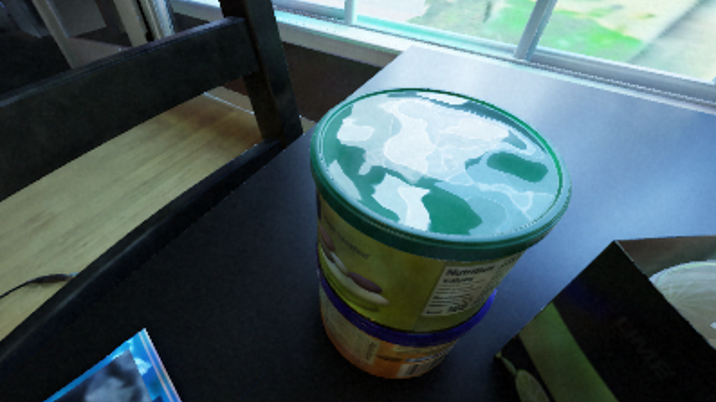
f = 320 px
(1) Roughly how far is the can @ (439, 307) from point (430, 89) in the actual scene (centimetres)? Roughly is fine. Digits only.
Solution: 9
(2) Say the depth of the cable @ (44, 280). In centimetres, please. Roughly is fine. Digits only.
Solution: 91
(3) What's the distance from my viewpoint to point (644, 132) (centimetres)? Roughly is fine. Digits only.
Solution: 37
